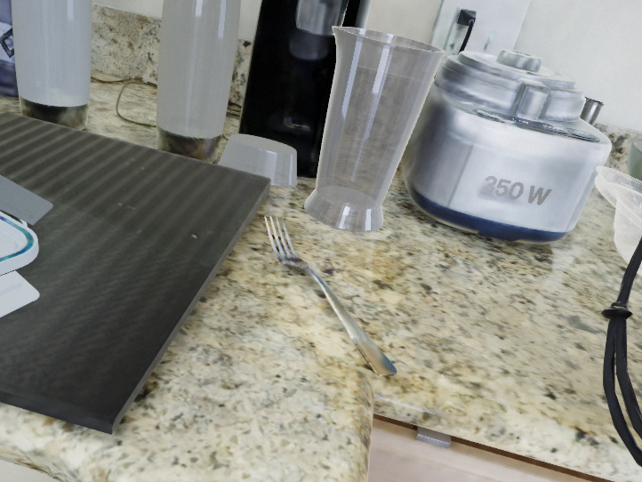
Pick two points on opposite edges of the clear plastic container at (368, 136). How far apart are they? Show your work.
Real span: about 20.4 cm
Opposite edges: (350, 231), (389, 33)
Span in the image = sqrt((389 - 350)^2 + (231 - 33)^2) = 202 px
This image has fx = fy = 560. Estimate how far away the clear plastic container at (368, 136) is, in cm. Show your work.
Distance = focal length * real span / span in the image = 560 * 20.4 / 202 = 56.6 cm
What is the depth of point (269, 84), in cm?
71.2
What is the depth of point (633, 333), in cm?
51.2
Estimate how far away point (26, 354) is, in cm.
32.1
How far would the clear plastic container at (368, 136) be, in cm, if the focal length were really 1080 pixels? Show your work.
Distance = focal length * real span / span in the image = 1080 * 20.4 / 202 = 109.1 cm
